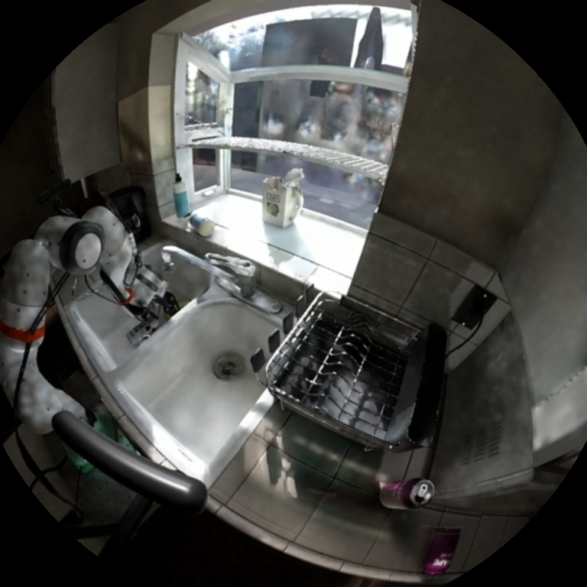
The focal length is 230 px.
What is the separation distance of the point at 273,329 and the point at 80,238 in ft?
1.822

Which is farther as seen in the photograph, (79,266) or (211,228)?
(211,228)

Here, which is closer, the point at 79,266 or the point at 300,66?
the point at 79,266

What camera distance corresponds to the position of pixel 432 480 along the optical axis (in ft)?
1.013

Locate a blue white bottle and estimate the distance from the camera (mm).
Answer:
[182, 188], 779 mm

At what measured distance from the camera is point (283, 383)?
501mm

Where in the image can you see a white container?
[272, 197]

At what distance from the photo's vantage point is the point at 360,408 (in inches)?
18.40

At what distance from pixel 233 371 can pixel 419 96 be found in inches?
35.97

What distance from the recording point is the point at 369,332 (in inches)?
23.97

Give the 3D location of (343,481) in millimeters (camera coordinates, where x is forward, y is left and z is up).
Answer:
(352, -105, -394)

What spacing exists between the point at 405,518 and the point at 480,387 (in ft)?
1.115

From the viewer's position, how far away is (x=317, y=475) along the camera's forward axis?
360 millimetres

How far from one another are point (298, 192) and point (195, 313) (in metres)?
0.560

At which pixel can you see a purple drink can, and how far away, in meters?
(405,494), 0.250 meters

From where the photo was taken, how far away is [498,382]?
0.294m

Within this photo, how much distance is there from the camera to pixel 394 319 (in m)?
0.548

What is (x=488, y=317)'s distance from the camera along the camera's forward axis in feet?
1.319

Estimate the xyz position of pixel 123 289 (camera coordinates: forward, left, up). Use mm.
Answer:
(535, 501, 12)

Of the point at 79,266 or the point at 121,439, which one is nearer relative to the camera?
the point at 79,266
